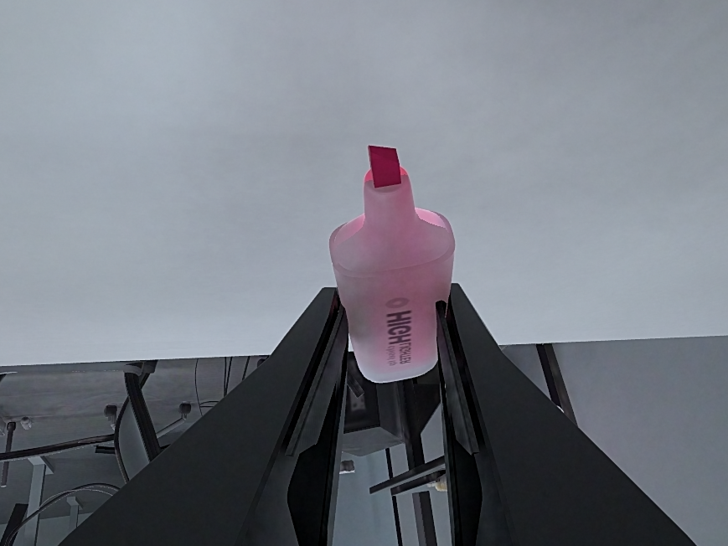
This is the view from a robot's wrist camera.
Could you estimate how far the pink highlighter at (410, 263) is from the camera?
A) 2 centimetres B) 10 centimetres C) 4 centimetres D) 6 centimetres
B) 10 centimetres

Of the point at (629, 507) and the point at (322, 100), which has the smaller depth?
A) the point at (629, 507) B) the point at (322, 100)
A) the point at (629, 507)

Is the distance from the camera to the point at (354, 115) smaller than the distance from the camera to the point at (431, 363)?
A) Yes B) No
B) No

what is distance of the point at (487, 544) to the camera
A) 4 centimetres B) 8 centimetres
B) 8 centimetres

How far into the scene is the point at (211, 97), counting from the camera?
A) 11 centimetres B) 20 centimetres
B) 20 centimetres

